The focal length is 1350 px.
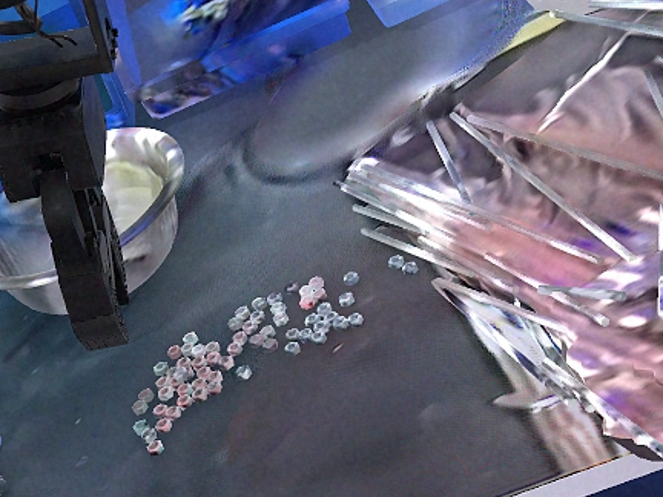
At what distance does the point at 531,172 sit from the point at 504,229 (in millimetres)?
60

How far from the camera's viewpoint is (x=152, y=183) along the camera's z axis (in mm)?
1051

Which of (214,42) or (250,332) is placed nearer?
(250,332)

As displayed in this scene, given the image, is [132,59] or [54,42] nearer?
[54,42]

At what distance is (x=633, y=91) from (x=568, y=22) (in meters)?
0.130

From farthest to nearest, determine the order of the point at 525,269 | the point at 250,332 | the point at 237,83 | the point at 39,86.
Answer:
the point at 237,83, the point at 250,332, the point at 525,269, the point at 39,86

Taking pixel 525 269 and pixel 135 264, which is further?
pixel 135 264

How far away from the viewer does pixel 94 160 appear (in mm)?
744

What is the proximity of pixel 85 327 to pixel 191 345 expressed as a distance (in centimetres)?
12.0

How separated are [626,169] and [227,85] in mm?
442

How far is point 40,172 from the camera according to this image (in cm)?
75.2

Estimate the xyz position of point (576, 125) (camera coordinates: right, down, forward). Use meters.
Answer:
(0.165, -0.083, 0.920)

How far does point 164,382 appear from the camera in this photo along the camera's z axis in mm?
887

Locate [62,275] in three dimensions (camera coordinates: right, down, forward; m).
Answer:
(-0.156, 0.016, 0.779)

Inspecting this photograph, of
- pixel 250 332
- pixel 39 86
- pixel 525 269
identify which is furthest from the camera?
pixel 250 332

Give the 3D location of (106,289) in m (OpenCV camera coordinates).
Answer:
(-0.132, 0.024, 0.788)

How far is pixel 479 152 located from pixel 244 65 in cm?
29.1

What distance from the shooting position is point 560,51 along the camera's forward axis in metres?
1.026

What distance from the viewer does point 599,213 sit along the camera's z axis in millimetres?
823

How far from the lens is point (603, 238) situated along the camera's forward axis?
31.19 inches

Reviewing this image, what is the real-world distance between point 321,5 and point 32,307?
0.364m

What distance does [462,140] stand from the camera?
983mm

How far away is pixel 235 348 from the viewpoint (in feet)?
2.914
